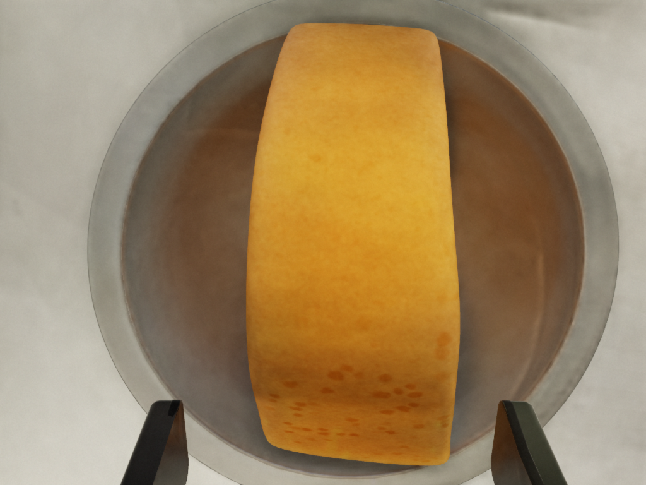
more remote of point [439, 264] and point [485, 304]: Point [485, 304].
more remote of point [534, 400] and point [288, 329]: Point [534, 400].
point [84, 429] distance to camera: 229 mm.
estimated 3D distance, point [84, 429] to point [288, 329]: 105 mm.
